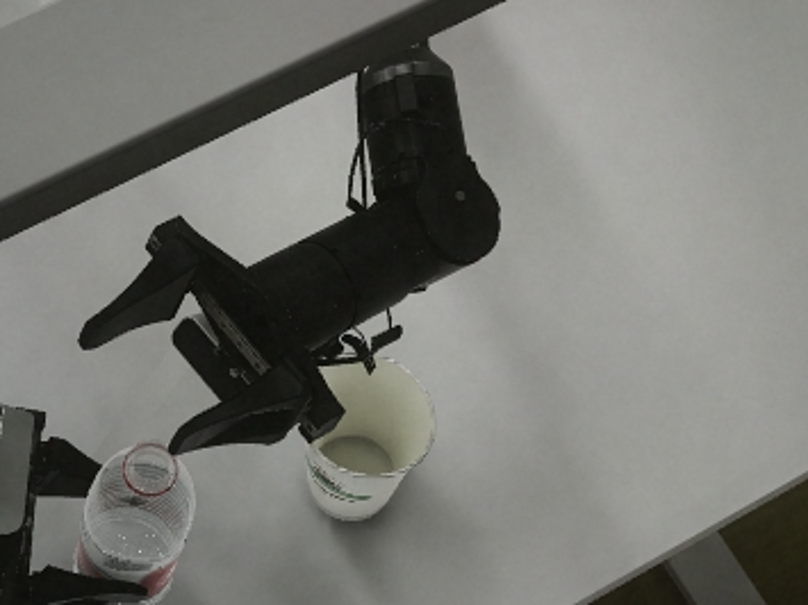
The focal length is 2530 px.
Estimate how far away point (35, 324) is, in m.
1.708
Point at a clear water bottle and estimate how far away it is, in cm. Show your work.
Location: (117, 547)
Opposite edges: (84, 511), (184, 544)
Apparent size = √((184 - 84)² + (544 - 511)²) = 105 px
Real size ≈ 6.1 cm
Distance = focal length × real size / apparent size = 2530 × 6.1 / 105 = 147.0 cm
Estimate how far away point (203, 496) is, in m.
1.672
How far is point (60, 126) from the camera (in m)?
0.573
